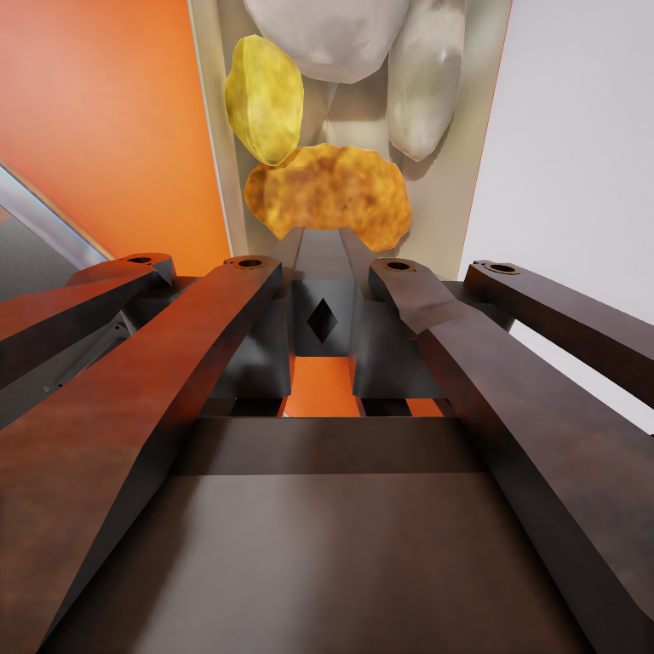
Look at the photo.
Query: Compute the depth of pixel (267,235) in camera coordinates. Don't use digits.
Result: One hundred fifty millimetres.
Query: Compute the depth of pixel (322,308) in camera coordinates. Don't use digits.
Result: Seventy-nine millimetres.
Query: Compute the depth of pixel (504,594) in camera coordinates. Don't use digits.
Result: Fourteen millimetres.
Query: Compute the depth of pixel (392,153) in camera coordinates. Don't use digits.
Result: One hundred fifty-four millimetres.
